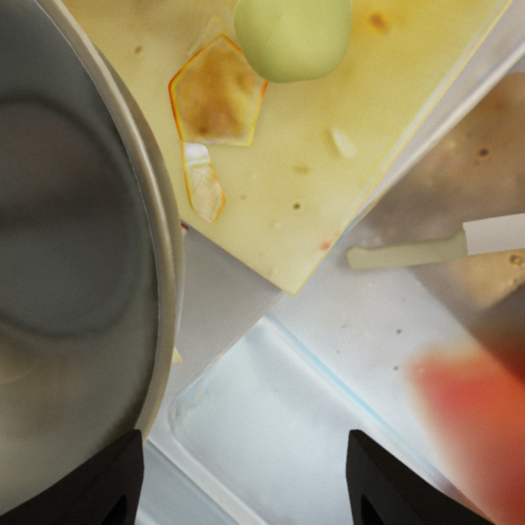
my fingertips and the vegetable peel located at (206,180), less than 30 cm apart?
Answer:
yes
Please say distance from gripper finger tip until pixel (65,363).
Answer:
18.4 cm
Which way is pixel (346,87) from the hand, and how far along each of the hand's axes?
Answer:
right: 5.9 cm, up: 10.2 cm, forward: 18.8 cm
Left or right of the gripper: pixel (193,31)?
Answer:
left
Up or down in the image to point at pixel (193,31)?
Answer:
up
If the hand keeps moving straight where it points, how far until the fingertips are level with pixel (193,31)?
Answer:
21.7 cm
